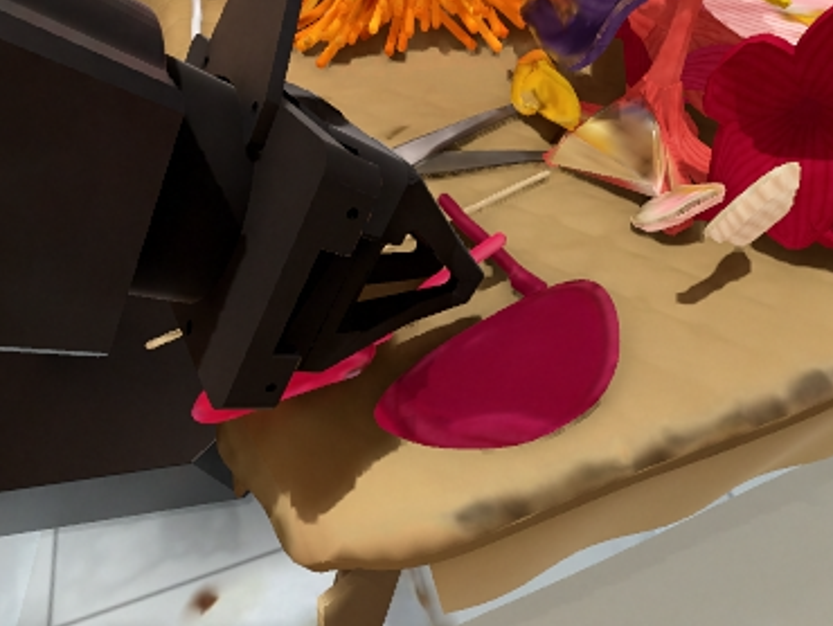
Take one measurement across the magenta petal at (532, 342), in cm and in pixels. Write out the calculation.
Physical size ~ 9.0 cm
Edges: (451, 447), (582, 279)
Apparent size = sqrt((582 - 451)**2 + (447 - 279)**2) = 213 px
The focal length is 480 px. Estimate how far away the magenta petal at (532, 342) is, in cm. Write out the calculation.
Depth = focal length * physical size / apparent size = 480 * 9.0 / 213 = 20.3 cm
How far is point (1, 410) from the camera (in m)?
0.727
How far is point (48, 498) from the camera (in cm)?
71.6
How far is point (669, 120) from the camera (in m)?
0.244
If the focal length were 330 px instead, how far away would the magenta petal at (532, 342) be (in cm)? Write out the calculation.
Depth = focal length * physical size / apparent size = 330 * 9.0 / 213 = 13.9 cm
